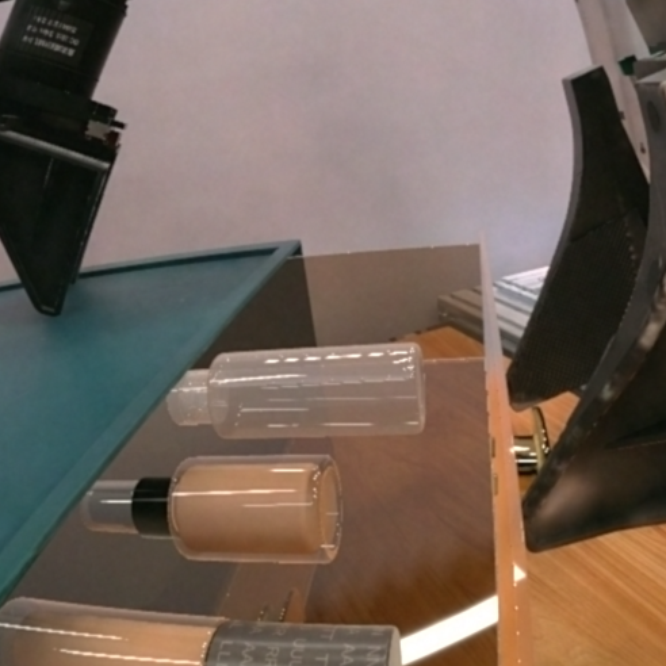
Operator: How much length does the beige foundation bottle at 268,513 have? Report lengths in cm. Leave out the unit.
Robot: 7.5
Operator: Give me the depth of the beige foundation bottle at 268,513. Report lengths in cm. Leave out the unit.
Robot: 20.1
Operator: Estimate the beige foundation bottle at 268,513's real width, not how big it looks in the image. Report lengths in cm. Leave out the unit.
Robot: 3.6
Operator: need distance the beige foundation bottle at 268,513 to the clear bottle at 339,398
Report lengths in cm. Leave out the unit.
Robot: 8.2
